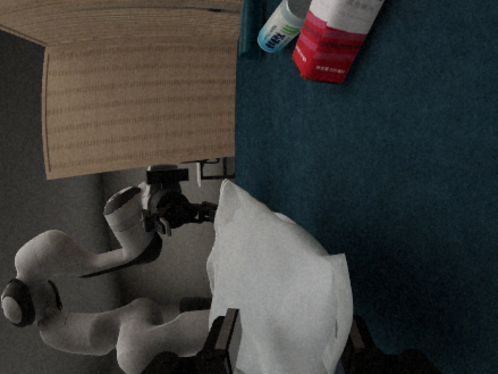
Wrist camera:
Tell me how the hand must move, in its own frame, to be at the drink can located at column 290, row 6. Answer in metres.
0.008 to the right / 0.305 up / 0.219 forward
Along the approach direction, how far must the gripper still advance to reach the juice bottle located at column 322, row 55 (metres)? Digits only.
0.138
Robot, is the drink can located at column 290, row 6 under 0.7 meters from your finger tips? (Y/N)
Y
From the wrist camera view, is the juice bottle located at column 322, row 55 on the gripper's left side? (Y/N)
N
